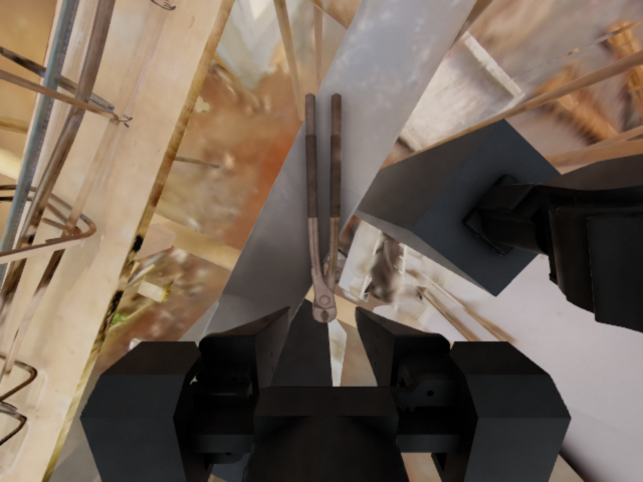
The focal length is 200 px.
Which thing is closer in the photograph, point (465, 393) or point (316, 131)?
point (465, 393)

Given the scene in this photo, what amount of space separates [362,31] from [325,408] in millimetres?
271

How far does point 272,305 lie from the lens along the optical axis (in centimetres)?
24.0

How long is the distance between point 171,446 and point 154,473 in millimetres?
17

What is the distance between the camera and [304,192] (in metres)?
0.210

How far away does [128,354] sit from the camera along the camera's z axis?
0.088 meters

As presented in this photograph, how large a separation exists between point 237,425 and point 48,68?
46.7 cm

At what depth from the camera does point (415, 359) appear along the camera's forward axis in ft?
0.319

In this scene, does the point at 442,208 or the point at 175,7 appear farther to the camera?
the point at 175,7

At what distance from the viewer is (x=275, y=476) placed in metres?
0.054

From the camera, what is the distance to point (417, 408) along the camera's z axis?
91 millimetres

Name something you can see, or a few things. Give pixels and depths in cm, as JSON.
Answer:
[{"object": "rebar cage", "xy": [71, 131], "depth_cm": 24.9}]

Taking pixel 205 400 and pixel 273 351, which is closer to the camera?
pixel 205 400

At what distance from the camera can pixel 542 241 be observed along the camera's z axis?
0.529 feet

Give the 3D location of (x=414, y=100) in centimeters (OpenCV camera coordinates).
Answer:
(8.9, -13.4, 19.2)

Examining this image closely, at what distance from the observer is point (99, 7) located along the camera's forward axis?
0.218 metres

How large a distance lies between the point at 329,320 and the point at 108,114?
0.388 m

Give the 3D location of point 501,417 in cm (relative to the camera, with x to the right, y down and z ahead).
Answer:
(6.4, 6.3, 7.1)
